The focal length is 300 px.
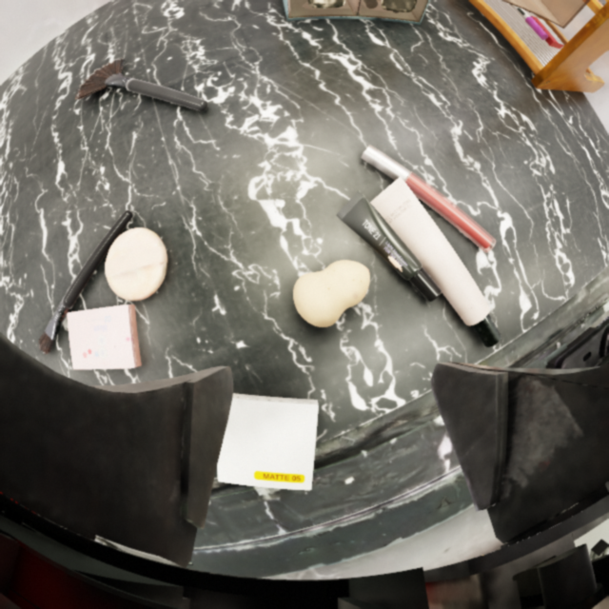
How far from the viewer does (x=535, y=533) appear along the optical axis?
48mm

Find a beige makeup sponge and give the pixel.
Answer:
(333, 287)

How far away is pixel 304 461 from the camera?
20.7cm

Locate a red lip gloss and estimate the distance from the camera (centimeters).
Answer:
(430, 197), 21.2 centimeters

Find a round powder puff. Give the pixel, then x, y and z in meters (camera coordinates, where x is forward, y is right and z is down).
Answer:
[144,269], at (0.212, -0.126, -0.027)

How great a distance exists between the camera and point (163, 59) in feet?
0.747

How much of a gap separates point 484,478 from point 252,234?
21.1cm

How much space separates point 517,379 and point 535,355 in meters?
0.225

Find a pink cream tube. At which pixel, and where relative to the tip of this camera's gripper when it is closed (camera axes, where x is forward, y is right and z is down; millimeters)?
[403,217], offset (96, 59, -86)

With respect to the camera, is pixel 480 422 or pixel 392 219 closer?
pixel 480 422

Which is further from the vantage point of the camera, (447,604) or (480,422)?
(480,422)

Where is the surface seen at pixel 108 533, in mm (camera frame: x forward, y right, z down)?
(34, -35, 41)

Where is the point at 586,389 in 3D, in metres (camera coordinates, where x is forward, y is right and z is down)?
(0.044, 0.064, 0.019)

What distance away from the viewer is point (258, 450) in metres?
0.207

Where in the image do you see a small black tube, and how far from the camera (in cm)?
[388, 243], 20.8 cm

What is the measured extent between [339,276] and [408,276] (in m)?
0.057

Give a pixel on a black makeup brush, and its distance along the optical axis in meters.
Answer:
(111, 72), 0.218 meters

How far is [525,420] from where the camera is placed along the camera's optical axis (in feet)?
0.214

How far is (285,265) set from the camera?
0.224 metres

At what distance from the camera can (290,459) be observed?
0.207 metres

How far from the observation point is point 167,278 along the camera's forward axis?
0.223 meters

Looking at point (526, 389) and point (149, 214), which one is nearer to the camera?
point (526, 389)

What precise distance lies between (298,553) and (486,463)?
9.62 inches
